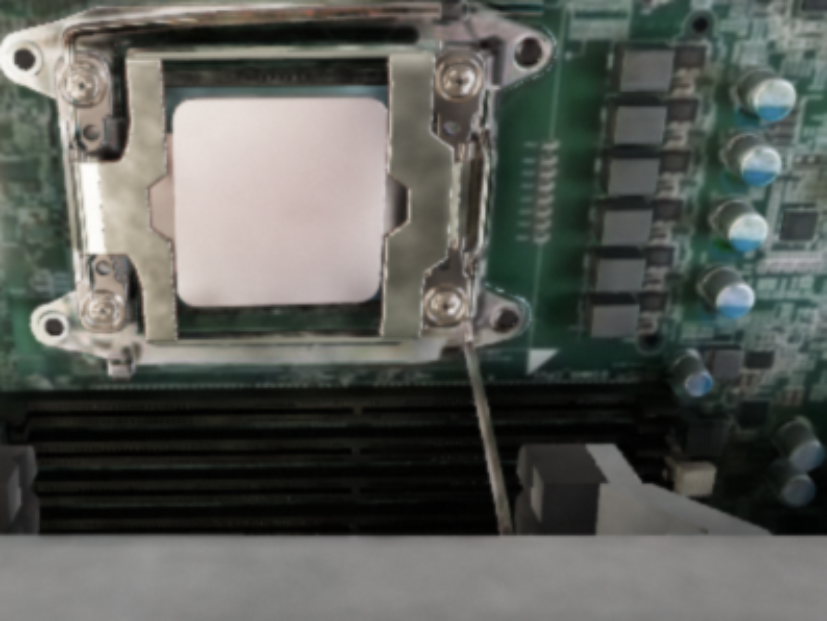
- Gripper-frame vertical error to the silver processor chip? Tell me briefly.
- About 40 mm up.
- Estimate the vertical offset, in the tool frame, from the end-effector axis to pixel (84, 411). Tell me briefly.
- Move 10 mm down.
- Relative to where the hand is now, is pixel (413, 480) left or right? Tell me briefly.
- Looks like right.
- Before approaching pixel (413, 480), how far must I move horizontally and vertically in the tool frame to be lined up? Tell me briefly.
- Move the gripper 29 mm right and 27 mm down.
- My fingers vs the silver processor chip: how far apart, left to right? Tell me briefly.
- Something like 4 mm right.
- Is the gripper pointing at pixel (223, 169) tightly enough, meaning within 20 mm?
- no
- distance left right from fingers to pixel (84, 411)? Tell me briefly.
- For pixel (84, 411): 42 mm left.
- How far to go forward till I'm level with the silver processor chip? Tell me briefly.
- Roughly 44 mm.
